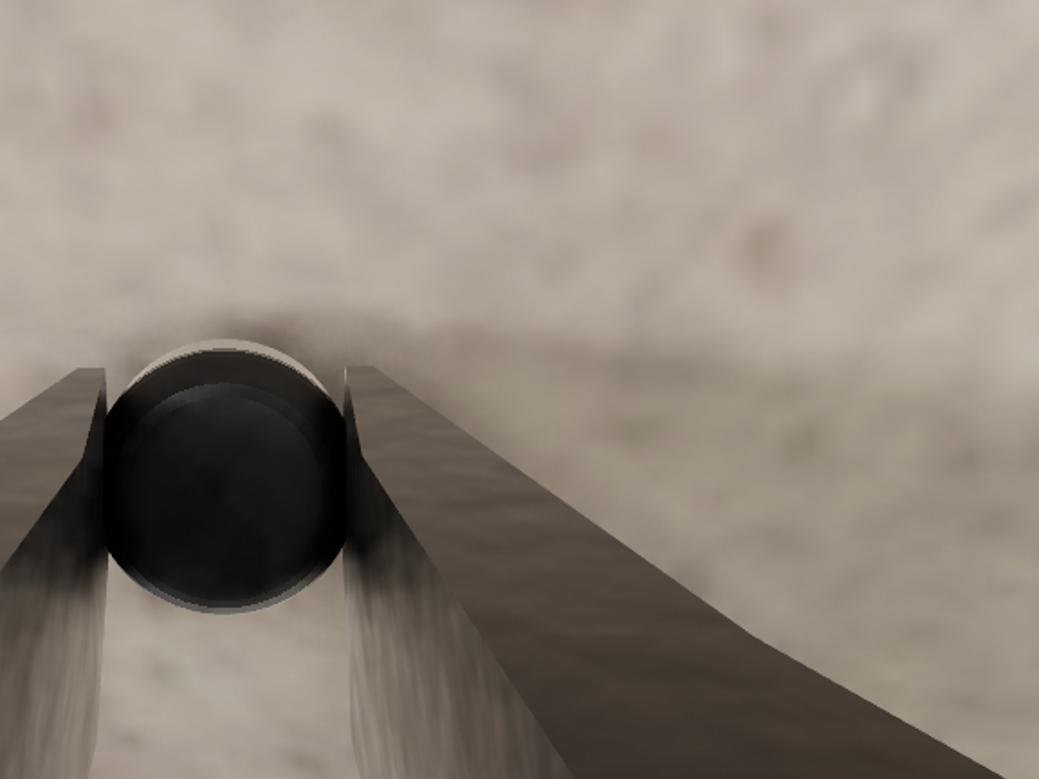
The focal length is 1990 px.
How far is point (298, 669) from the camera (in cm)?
14.4
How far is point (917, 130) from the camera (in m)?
0.11
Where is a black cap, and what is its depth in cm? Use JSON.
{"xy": [248, 513], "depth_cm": 10.6}
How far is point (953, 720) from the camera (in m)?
0.14
